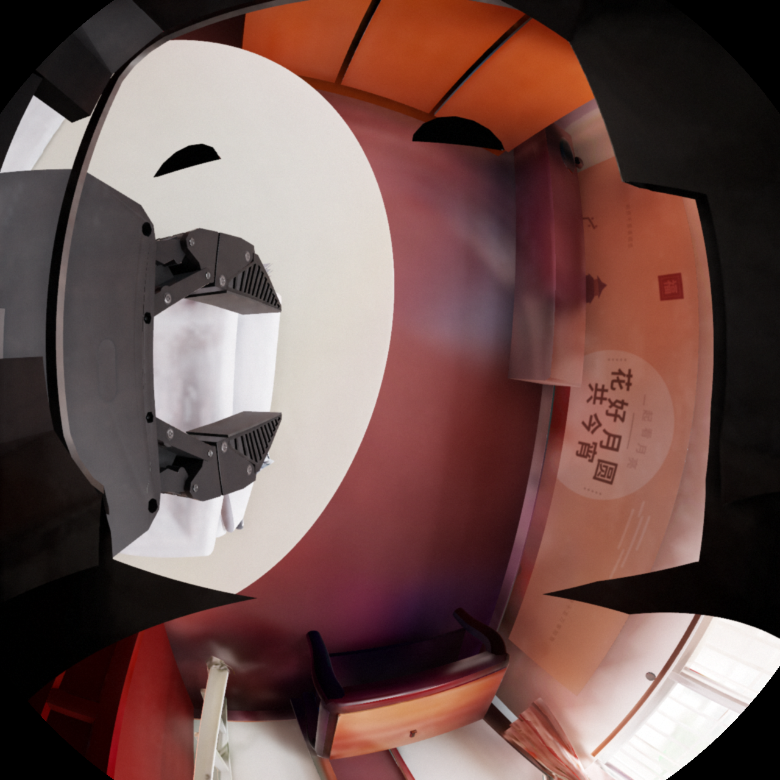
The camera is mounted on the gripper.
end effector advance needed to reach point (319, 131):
5 inches
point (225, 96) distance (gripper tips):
14 inches
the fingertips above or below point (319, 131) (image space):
below
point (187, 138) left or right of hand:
left
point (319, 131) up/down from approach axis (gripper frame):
11 inches up
